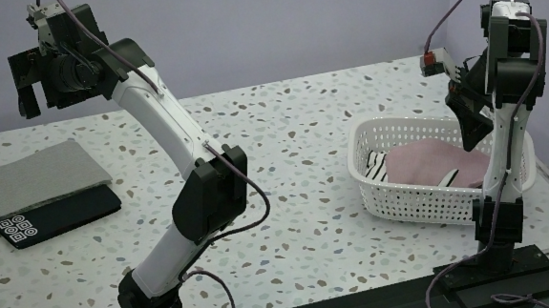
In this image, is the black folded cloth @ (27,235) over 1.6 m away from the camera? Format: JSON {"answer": true}
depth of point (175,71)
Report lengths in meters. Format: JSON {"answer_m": 3.24}
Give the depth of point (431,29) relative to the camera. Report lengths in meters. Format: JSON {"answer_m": 3.43}
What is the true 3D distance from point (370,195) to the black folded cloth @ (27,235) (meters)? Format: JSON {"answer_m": 0.61}
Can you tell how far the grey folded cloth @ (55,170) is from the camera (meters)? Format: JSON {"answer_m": 2.98}
